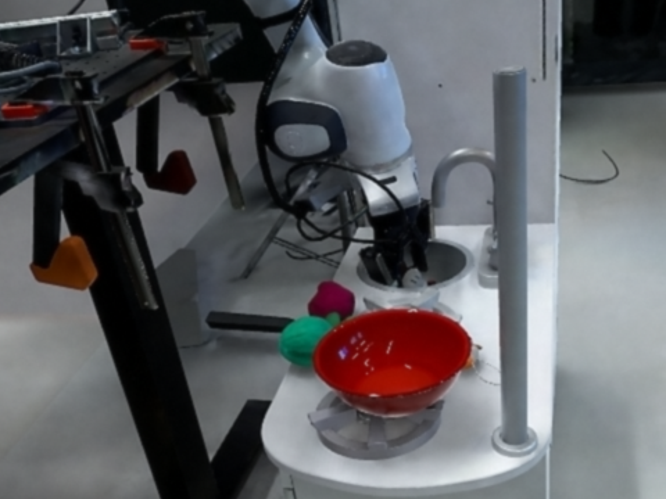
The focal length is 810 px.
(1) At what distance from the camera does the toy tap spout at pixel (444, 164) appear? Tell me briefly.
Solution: Measured from the camera, the toy tap spout at pixel (444, 164) is 1.050 m away.
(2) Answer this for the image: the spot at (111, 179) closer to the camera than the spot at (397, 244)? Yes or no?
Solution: yes
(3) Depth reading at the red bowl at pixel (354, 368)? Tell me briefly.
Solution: The estimated depth of the red bowl at pixel (354, 368) from the camera is 0.853 m.
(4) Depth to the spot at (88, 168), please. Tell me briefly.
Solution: The spot at (88, 168) sits 0.850 m from the camera.
